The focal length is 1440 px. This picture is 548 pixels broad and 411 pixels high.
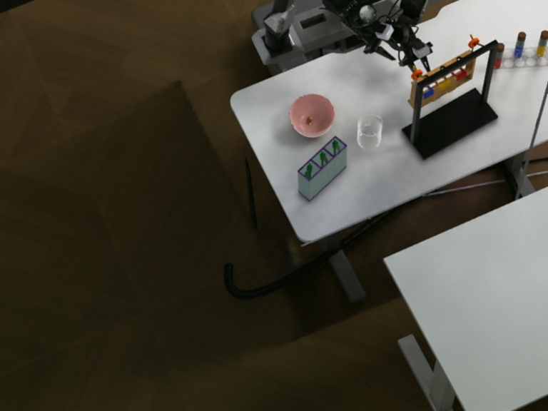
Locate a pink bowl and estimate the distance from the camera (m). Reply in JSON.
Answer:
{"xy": [317, 113], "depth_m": 4.664}

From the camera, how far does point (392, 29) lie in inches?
170.38

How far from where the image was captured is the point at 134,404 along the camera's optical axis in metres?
5.048

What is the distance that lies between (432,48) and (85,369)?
1.667 metres

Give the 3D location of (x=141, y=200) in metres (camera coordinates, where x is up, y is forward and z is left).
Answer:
(0.020, 5.399, 0.498)

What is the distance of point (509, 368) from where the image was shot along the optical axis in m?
4.275

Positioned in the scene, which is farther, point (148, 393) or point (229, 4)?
point (229, 4)

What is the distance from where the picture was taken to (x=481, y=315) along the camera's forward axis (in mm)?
4352

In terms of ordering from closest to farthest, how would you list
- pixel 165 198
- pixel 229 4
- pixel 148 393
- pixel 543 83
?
pixel 543 83, pixel 148 393, pixel 165 198, pixel 229 4

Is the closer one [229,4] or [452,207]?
[452,207]

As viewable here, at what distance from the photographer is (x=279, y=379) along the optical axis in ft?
16.637

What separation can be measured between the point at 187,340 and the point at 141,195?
0.615 meters

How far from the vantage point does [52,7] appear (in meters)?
5.792

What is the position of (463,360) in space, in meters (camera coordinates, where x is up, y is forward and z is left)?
(-0.464, 4.290, -0.566)

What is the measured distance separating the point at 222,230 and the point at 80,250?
0.531 m

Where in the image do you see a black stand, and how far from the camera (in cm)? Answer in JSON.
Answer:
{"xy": [429, 135], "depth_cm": 461.1}

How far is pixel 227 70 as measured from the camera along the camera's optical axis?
5.635 m

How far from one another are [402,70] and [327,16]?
386 mm

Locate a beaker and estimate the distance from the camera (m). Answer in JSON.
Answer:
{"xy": [370, 130], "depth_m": 4.637}

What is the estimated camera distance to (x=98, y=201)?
5.402 m
